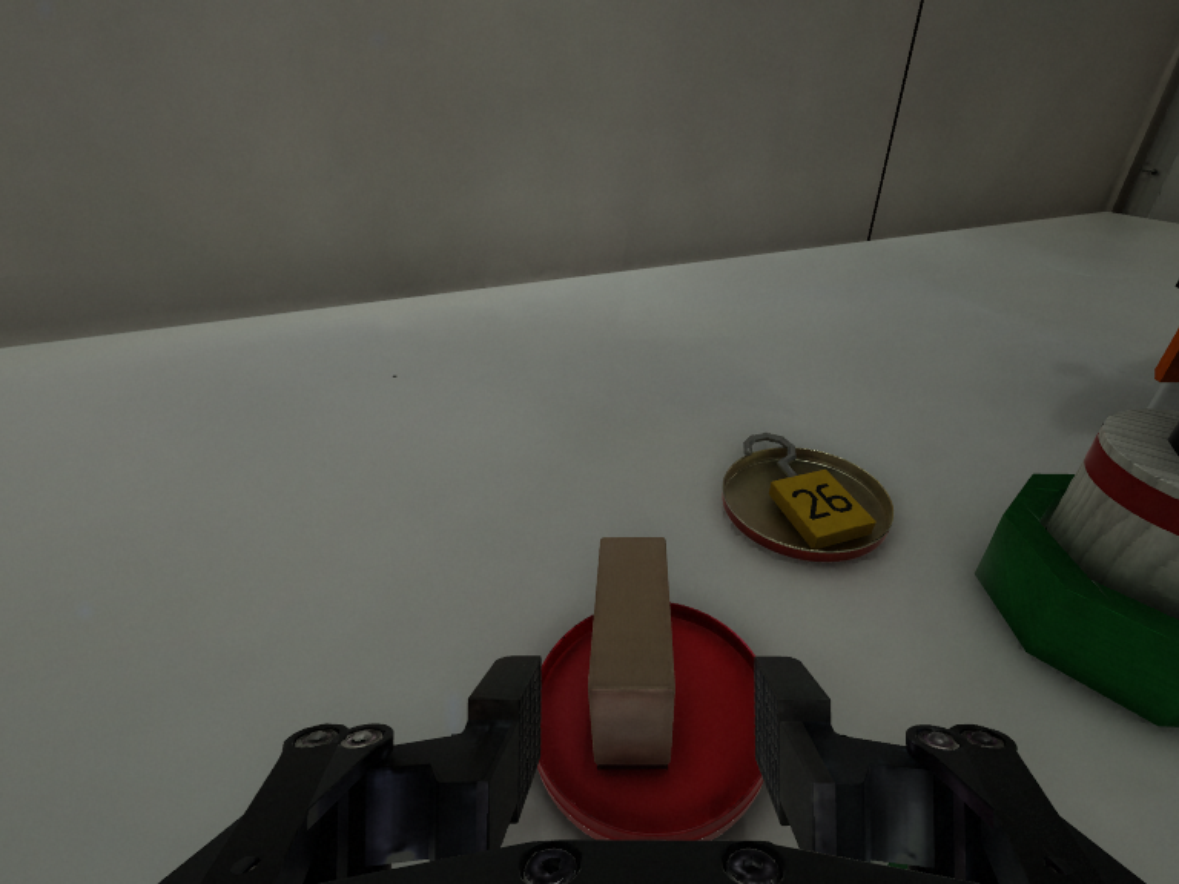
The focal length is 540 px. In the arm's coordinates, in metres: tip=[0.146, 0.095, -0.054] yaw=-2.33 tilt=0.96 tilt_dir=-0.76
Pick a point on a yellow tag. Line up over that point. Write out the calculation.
Yellow tag: at (820, 491)
Going straight down, the gripper lands at: (644, 830)
Gap right in the image ≈ 0.069 m
Gap up in the image ≈ 0.114 m
Image right, in the arm's axes = (cos(yaw), sin(yaw)) = (cos(-2.33), sin(-2.33)) = (-0.688, -0.725)
Image up, in the arm's axes = (-sin(yaw), cos(yaw)) = (0.725, -0.688)
Move = gap right × image right + gap up × image up = 0.069 × (-0.688, -0.725) + 0.114 × (0.725, -0.688) = (0.035, -0.128) m
Target = tip + move = (0.146, 0.095) + (0.035, -0.128) = (0.181, -0.033) m
Distance to move = √(0.035² + (-0.128)²) = 0.133 m
Already lined up (within 0.02 m)? 0.133 ≥ 0.02, so no
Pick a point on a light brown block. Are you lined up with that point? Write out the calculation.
Light brown block: at (640, 579)
Going straight down, the gripper lands at: (644, 830)
Gap right in the image ≈ -0.001 m
Gap up in the image ≈ 0.040 m
Image right, in the arm's axes = (cos(yaw), sin(yaw)) = (cos(-2.33), sin(-2.33)) = (-0.688, -0.725)
Image up, in the arm's axes = (-sin(yaw), cos(yaw)) = (0.725, -0.688)
Move = gap right × image right + gap up × image up = -0.001 × (-0.688, -0.725) + 0.040 × (0.725, -0.688) = (0.030, -0.027) m
Target = tip + move = (0.146, 0.095) + (0.030, -0.027) = (0.176, 0.068) m
Distance to move = √(0.030² + (-0.027)²) = 0.040 m
Lined up (within 0.02 m)? 0.040 ≥ 0.02, so no
